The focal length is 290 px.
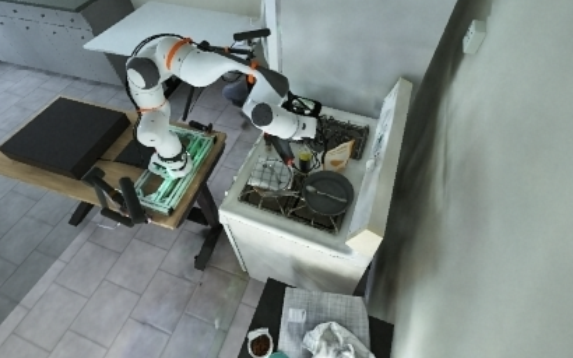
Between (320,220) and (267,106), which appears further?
(320,220)

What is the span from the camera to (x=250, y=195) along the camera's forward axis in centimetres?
126.1

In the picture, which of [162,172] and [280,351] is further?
[162,172]

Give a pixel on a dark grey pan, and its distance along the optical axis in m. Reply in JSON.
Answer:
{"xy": [324, 202], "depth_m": 1.165}

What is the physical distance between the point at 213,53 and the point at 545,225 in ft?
2.84

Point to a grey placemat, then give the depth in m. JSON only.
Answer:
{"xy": [315, 308], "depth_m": 1.139}

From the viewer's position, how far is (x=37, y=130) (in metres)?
1.57

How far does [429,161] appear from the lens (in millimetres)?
1234

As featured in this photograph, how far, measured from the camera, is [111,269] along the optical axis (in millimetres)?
1984

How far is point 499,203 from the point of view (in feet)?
1.97

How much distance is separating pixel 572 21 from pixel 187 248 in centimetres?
211.7

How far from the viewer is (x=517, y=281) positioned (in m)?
0.49

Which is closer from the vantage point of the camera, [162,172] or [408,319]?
[408,319]

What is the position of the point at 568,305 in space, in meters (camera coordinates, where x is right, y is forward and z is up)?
(0.357, 0.382, -0.157)

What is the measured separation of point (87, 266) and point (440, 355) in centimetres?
216.5

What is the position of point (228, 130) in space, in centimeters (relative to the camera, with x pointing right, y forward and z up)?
(-56.2, 268.3, 48.1)

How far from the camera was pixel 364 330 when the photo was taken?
109.7 cm

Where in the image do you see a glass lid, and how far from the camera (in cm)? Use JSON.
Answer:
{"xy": [274, 175], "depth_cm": 117.3}

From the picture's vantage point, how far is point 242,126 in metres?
2.71

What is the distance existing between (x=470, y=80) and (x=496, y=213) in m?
0.60
